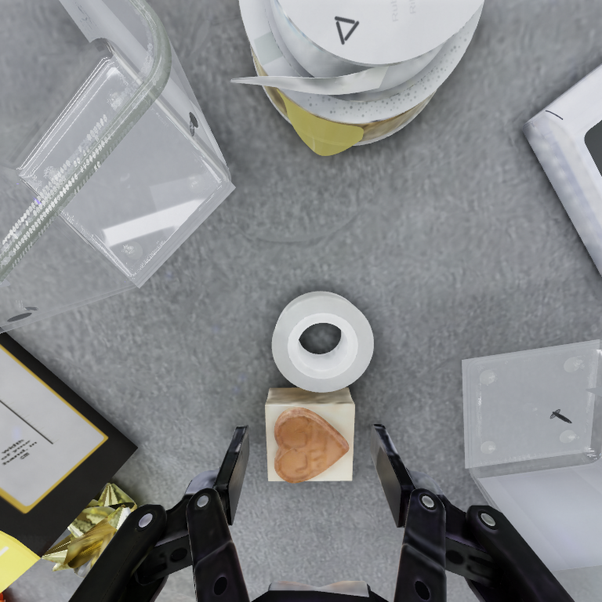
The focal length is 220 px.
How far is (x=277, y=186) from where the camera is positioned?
11.8 cm

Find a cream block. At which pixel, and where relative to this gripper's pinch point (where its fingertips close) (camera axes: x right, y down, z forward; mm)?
[324, 450], offset (8, 3, -17)

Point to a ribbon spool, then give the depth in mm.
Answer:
[337,129], 100 mm

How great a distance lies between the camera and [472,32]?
8.9 cm

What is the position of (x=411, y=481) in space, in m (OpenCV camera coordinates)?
(0.048, 0.079, 0.095)

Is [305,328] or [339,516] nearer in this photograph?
[305,328]

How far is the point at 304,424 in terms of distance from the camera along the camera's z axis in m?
0.120

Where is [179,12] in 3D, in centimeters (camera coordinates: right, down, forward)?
(-5.9, -13.9, 10.4)

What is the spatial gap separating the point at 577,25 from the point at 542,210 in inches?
3.32

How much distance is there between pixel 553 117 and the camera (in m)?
0.100

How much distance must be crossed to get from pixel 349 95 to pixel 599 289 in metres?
0.179

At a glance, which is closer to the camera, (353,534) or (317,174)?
(317,174)

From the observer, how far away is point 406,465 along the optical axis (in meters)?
0.150

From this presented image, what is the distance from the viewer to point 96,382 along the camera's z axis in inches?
5.46

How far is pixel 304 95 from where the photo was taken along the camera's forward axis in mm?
93

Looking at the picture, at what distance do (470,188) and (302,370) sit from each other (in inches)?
5.32

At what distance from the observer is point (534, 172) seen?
0.117 m

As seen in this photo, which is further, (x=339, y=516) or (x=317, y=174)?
(x=339, y=516)

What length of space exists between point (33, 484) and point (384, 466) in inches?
6.71
